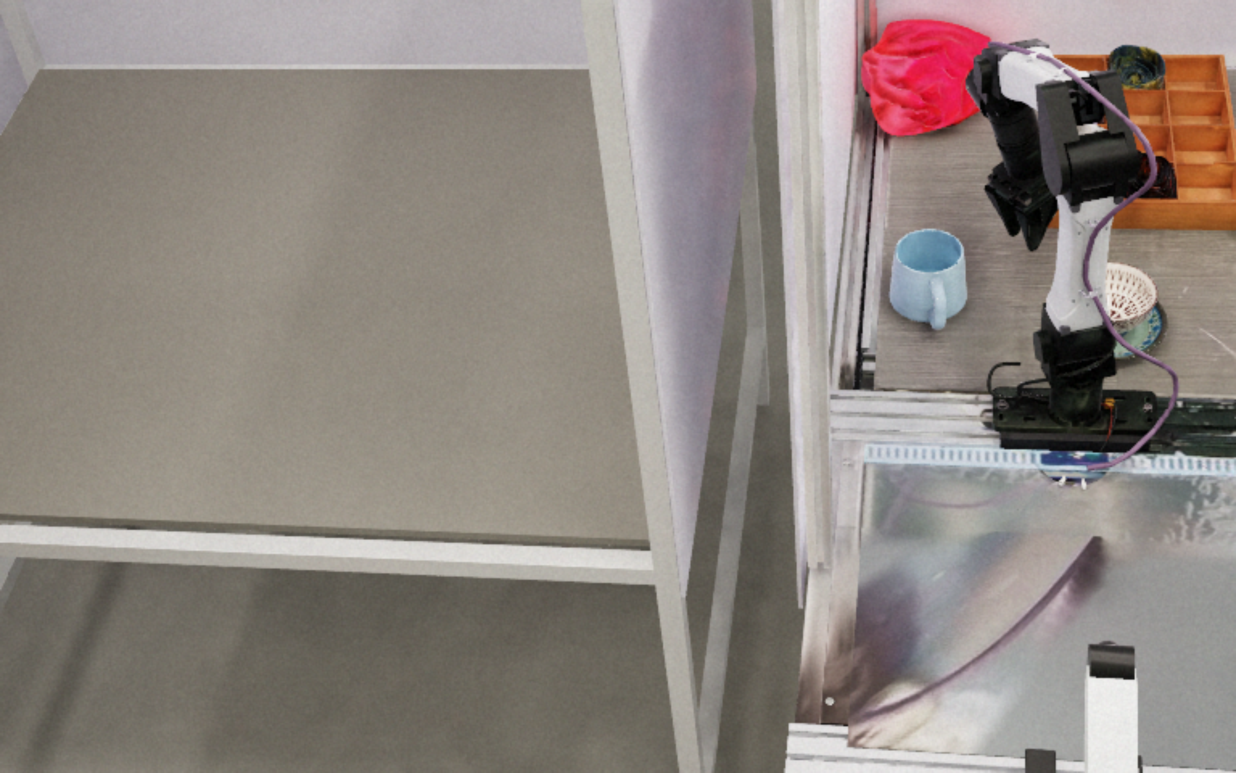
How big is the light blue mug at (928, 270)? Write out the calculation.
Real size ~ 12.7 cm
Edges: (928, 228), (928, 321)
Apparent size = 321 - 228 = 93 px
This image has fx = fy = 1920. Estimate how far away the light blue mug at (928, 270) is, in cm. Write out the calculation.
Depth = focal length * real size / apparent size = 1920 * 12.7 / 93 = 262.2 cm
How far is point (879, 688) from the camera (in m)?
2.15
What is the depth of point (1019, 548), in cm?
228.0
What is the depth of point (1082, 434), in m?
2.38
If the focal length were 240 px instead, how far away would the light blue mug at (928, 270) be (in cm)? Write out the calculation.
Depth = focal length * real size / apparent size = 240 * 12.7 / 93 = 32.8 cm
